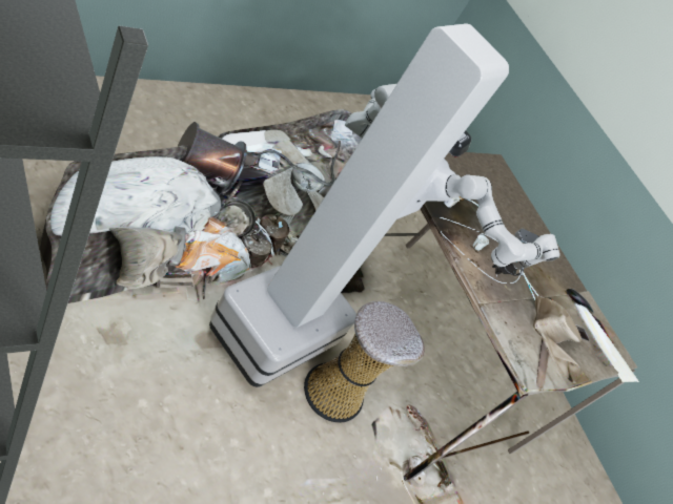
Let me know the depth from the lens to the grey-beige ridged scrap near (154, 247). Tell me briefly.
Maybe 283 centimetres.
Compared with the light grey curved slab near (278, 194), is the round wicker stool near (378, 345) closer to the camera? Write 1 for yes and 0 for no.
1
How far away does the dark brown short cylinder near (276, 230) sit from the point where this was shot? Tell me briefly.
About 344 centimetres.
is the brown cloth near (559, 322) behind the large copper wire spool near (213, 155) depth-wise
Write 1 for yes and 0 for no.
0
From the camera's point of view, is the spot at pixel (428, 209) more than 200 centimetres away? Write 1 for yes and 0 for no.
1
